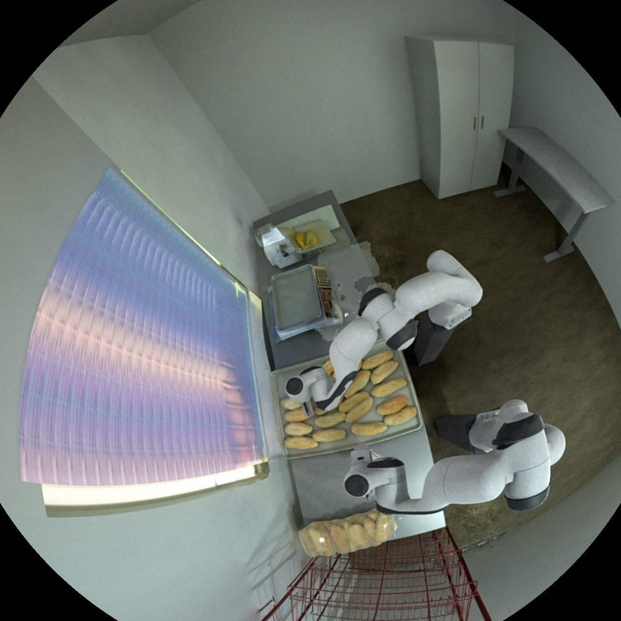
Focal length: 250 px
> distance camera the metal weighing pan @ (294, 299)
Tell me briefly.
About 51.1 inches from the camera.
> Does pixel (176, 518) appear deeper in the image than the red wire rack @ (453, 542)?
No.
> Quick one: depth of pixel (529, 493)? Answer in a sentence.
It's about 9.9 inches away.
> The metal weighing pan @ (294, 299) from the red wire rack @ (453, 542), distance? Answer in a sentence.
It comes to 61.6 inches.
> Tell me the distance from the viewpoint to pixel (527, 347). Answer in a sentence.
It's about 62.3 inches away.
> Pixel (454, 268) — depth? Tell me briefly.
Roughly 30.8 inches.
> Camera distance of pixel (51, 217)? Tell me briefly.
Looks like 14.9 inches.
